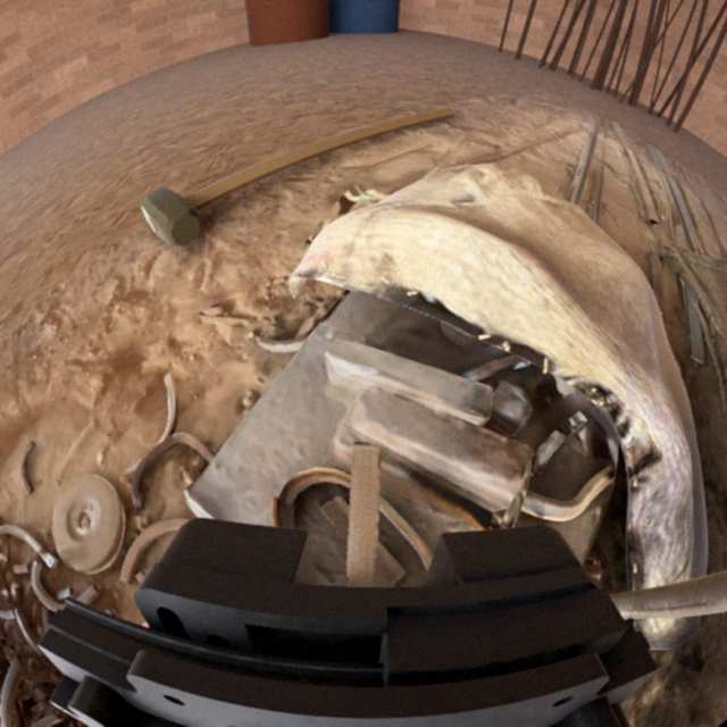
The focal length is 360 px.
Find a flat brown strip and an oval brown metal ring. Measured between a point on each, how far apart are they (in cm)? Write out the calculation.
Flat brown strip: pixel (369, 460), depth ≈ 17.1 cm
Oval brown metal ring: pixel (280, 519), depth ≈ 18.1 cm
Offset across the image ≈ 6.2 cm
Depth offset = 18.1 − 17.1 = 1.0 cm
Distance = √(offset across the image² + depth offset²) = √(6.2² + 1.0²) = 6.3 cm
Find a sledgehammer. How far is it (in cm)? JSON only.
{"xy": [168, 220], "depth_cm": 38.6}
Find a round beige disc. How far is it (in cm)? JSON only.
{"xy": [102, 535], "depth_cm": 23.4}
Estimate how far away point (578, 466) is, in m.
0.21
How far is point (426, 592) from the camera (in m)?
0.04
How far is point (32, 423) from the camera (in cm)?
31.1
